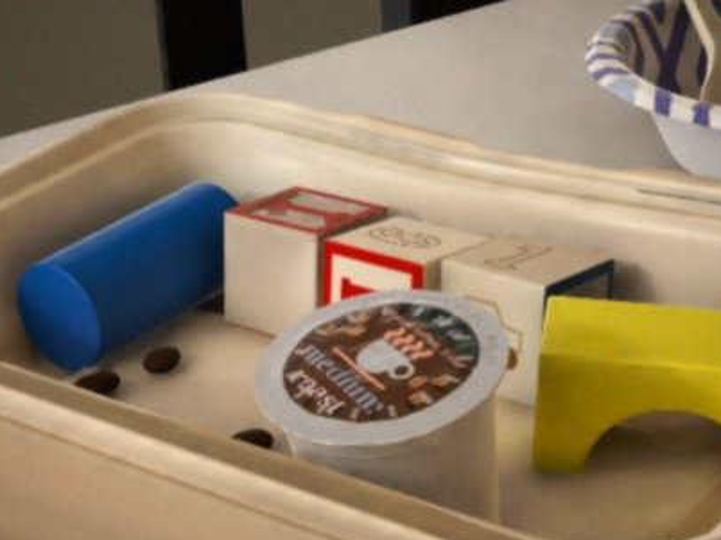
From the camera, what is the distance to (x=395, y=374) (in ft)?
1.29

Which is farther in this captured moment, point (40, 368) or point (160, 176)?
point (160, 176)

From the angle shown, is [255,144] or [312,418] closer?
[312,418]

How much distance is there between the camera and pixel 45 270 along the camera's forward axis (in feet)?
1.64

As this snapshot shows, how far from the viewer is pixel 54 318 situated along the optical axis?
0.51m

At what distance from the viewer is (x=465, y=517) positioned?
1.172ft

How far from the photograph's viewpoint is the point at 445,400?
1.265 feet

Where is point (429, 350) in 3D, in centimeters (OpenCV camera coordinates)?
(1.4, 1.6, 39.9)

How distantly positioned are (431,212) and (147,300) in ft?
0.25

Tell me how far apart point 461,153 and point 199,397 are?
0.309 feet

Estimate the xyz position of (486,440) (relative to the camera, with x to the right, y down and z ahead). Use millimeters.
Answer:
(25, 33, 399)

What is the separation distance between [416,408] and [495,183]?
0.14 m

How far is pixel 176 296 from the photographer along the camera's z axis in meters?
0.52

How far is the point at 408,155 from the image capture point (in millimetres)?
530

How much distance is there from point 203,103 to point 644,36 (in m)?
0.15

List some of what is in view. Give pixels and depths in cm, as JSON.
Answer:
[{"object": "yellow block", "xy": [669, 352], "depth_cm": 43.3}, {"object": "blue cylinder", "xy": [69, 296], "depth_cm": 49.8}]

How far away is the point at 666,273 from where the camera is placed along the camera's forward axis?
0.48 metres

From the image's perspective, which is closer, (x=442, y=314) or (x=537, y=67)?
(x=442, y=314)
